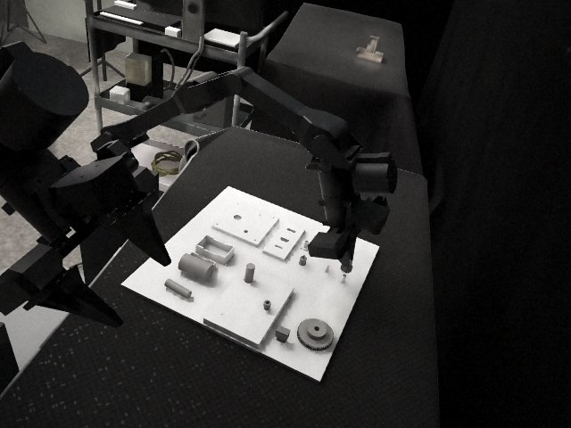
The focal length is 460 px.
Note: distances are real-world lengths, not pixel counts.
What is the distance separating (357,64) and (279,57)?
35.4cm

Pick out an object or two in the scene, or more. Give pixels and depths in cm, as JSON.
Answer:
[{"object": "cart", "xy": [103, 38], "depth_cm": 198.4}, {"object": "large grey cylinder", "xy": [186, 266], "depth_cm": 83.8}, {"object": "small carton", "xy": [138, 71], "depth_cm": 206.0}, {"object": "large grey gear", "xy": [309, 330], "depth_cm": 77.3}]

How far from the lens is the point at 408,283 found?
0.939 meters

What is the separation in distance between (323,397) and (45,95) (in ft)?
1.881

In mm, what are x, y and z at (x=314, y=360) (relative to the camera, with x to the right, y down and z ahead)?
(47, 240, 751)

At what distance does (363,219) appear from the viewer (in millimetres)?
789

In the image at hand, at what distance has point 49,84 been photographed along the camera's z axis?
348mm

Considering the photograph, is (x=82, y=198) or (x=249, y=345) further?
(x=249, y=345)

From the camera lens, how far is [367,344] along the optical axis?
2.635 ft

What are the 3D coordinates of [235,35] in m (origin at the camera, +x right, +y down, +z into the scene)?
(-0.202, -0.717, 1.841)

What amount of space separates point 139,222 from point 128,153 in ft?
0.309

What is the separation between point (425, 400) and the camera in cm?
73.0

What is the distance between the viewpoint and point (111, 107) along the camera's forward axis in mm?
2031

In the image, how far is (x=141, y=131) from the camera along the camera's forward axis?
935mm

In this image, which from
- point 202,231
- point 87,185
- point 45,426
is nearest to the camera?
point 87,185

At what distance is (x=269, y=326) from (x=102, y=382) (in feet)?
0.881

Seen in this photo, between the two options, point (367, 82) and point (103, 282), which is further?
point (367, 82)

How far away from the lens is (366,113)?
1960mm
